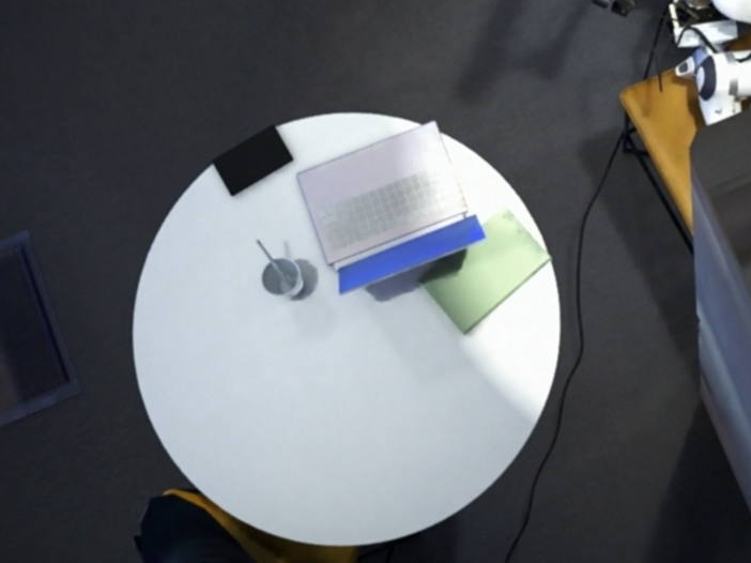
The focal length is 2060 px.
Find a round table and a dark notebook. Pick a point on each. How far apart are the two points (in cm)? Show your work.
Round table: at (250, 369), depth: about 420.4 cm
Dark notebook: at (244, 171), depth: about 428.4 cm
Offset across the image: about 40.3 cm
Depth offset = 428.4 - 420.4 = 8.0 cm
Distance = sqrt(offset across the image^2 + depth offset^2) = sqrt(40.3^2 + 8.0^2) = 41.1 cm
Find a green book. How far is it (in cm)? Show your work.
Location: (483, 270)
Edge pixels: (441, 308), (528, 232)
Span in the image = sqrt((528 - 441)^2 + (308 - 232)^2) = 116 px
Real span: about 23.3 cm
Depth = focal length * real span / span in the image = 2060 * 23.3 / 116 = 413.8 cm
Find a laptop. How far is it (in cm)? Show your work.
Location: (412, 187)
Edge pixels: (317, 235), (457, 181)
Span in the image = sqrt((457 - 317)^2 + (235 - 181)^2) = 150 px
Real span: about 30.8 cm
Depth = focal length * real span / span in the image = 2060 * 30.8 / 150 = 423.0 cm
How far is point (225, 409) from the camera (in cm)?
419.1
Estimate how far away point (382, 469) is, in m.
4.135
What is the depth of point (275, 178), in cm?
428.5
